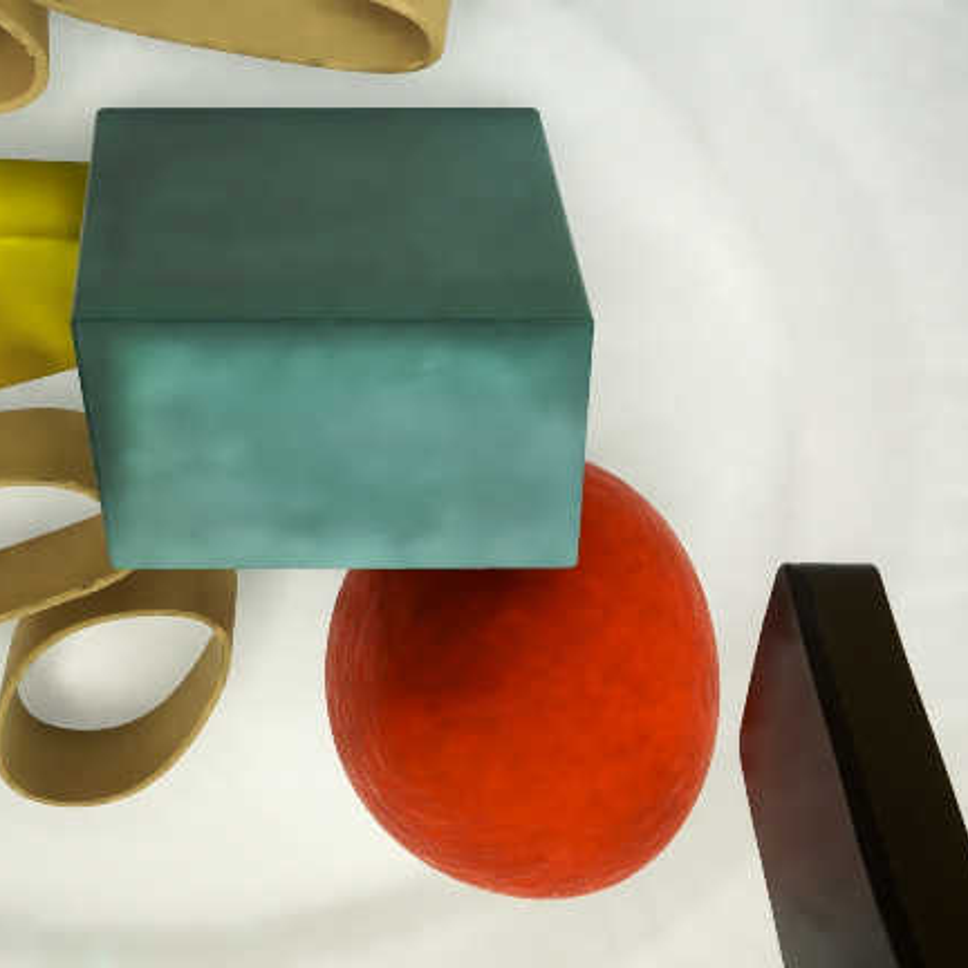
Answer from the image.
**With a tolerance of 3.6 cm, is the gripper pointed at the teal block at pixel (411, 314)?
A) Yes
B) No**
A) Yes

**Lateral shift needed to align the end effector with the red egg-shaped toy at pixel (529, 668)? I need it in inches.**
Right 0.7 in.

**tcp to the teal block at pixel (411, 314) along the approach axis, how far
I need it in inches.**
0.7 in.

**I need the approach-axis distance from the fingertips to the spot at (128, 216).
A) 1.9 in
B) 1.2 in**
B) 1.2 in

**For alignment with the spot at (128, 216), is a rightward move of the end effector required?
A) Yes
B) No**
B) No

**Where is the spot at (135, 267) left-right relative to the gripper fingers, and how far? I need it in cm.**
Left 1.7 cm.

